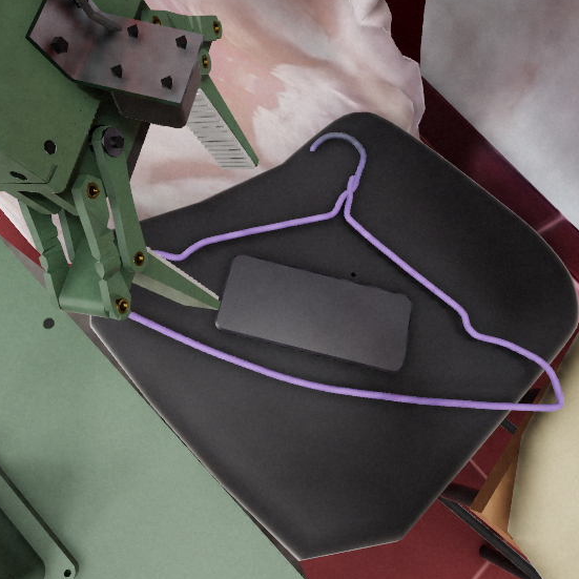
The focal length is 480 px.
> Check whether the distance from the camera to the purple wire hanger at [350, 220] is below 70 cm. (yes/no)
yes
> What distance separates the spot at pixel [420, 294] from the camera? (in cm)
around 43.6 cm
> Relative to the spot at pixel [50, 2], how far back does the phone at [330, 301] sit? (in cm)
around 28.0 cm
